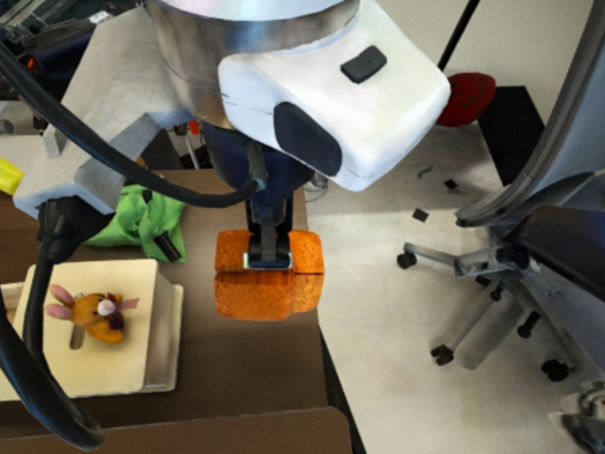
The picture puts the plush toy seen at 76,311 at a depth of 30.9 cm.
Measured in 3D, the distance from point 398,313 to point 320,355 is 82.0 cm.
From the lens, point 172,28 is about 11.7 cm away.
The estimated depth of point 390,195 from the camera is 143.0 cm.
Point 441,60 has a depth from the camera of 157.6 cm.
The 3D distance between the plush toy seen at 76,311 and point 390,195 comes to 129.4 cm.
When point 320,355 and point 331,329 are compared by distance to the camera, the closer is point 320,355.
